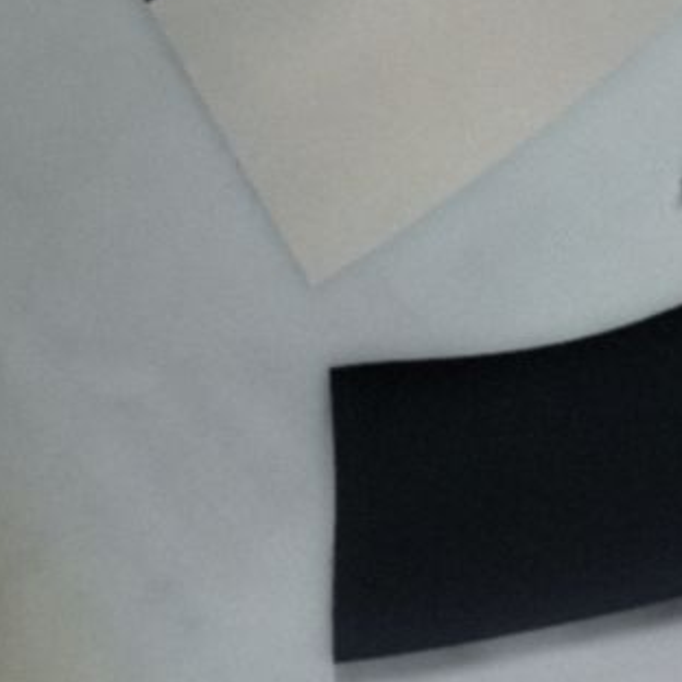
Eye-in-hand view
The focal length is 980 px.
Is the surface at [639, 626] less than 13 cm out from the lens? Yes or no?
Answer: No.
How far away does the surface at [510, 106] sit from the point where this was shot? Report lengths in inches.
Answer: Around 10.7 in.
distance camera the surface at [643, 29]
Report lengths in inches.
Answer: Around 10.7 in.
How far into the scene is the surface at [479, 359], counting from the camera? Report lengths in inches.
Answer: Around 11.0 in.
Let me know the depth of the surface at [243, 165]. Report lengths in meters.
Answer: Around 0.271 m.
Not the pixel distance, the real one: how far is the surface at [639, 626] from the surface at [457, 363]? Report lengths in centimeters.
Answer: Around 9.3 cm.
